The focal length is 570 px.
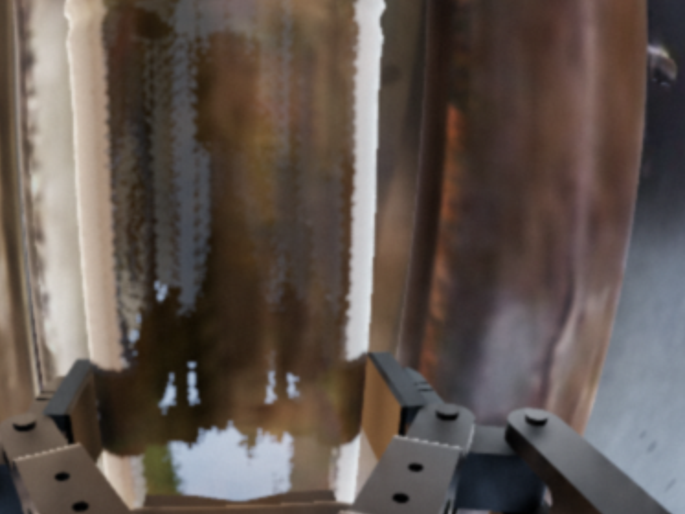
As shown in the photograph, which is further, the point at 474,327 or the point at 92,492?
the point at 474,327

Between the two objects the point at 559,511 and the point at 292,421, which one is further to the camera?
the point at 292,421

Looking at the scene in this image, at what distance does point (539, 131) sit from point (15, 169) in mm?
153

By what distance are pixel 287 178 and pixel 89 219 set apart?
0.143 ft

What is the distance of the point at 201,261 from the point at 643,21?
0.488 ft

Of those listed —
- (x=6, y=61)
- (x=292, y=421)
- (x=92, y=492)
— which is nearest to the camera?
(x=92, y=492)

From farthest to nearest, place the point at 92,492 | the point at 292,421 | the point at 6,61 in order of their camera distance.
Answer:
the point at 6,61 > the point at 292,421 > the point at 92,492

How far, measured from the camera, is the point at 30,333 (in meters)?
0.164

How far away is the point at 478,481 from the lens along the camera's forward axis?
0.355 ft

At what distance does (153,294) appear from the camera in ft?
0.343

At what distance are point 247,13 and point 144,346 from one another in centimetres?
6.7

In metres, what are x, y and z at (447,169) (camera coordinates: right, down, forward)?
(0.032, -0.026, 0.166)

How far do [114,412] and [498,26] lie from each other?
5.55 inches

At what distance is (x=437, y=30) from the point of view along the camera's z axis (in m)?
0.166

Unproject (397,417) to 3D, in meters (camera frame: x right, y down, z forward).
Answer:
(0.013, 0.035, 0.121)

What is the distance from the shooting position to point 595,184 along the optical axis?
0.150 metres

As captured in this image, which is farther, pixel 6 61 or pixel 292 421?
pixel 6 61

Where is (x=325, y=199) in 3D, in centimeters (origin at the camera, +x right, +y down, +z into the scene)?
(-0.3, -1.1, 11.0)

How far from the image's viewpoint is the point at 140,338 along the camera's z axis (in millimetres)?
108

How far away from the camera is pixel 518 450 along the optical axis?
0.345 ft

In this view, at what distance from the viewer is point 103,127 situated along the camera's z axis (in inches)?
3.98

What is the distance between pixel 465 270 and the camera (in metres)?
0.164

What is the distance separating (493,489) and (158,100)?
0.329ft
